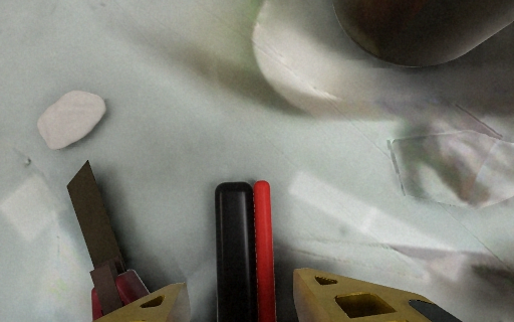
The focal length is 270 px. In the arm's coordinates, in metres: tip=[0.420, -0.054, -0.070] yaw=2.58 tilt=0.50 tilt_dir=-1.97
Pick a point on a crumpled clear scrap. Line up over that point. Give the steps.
Crumpled clear scrap: at (462, 178)
Going straight down, the gripper lands at: (243, 280)
Gap right in the image ≈ 0.079 m
Gap up in the image ≈ 0.030 m
Image right, in the arm's axes = (cos(yaw), sin(yaw)) = (cos(2.58), sin(2.58)) = (-0.846, 0.533)
Image up, in the arm's axes = (-sin(yaw), cos(yaw)) = (-0.533, -0.846)
Move = gap right × image right + gap up × image up = 0.079 × (-0.846, 0.533) + 0.030 × (-0.533, -0.846) = (-0.083, 0.017) m
Target = tip + move = (0.420, -0.054) + (-0.083, 0.017) = (0.337, -0.037) m
Distance to move = √((-0.083)² + 0.017²) = 0.085 m
Lined up before moving (within 0.02 m)? 0.085 ≥ 0.02, so no
